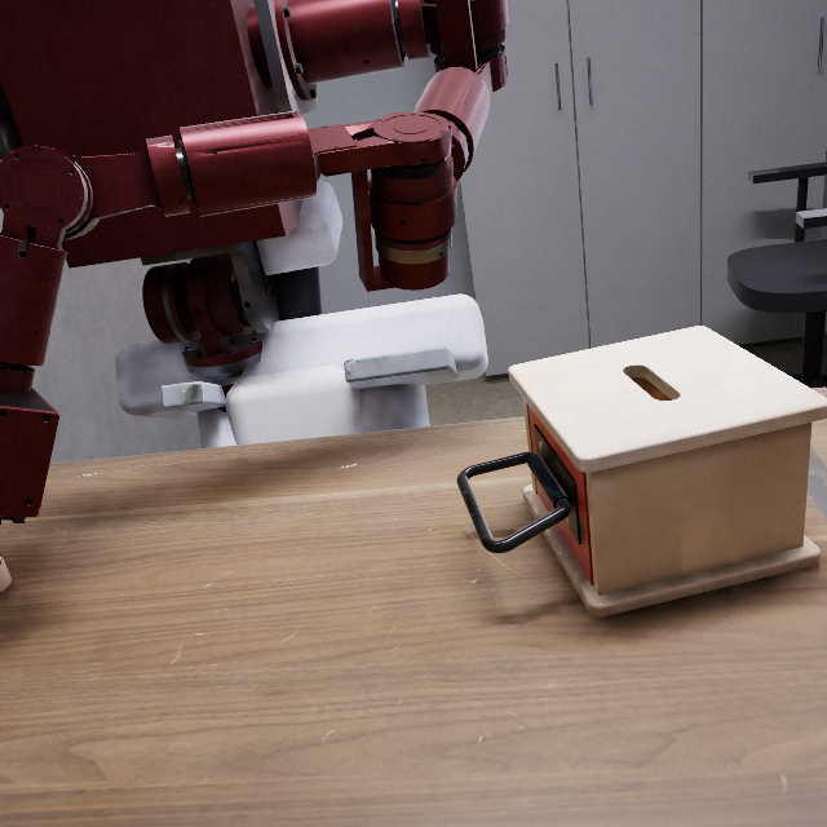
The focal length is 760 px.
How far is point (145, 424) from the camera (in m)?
2.09
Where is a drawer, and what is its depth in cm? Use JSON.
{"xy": [545, 458], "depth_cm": 51.7}
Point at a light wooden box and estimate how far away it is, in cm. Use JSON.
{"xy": [646, 463], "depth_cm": 43.1}
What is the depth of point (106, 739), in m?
0.44
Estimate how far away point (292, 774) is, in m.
0.39
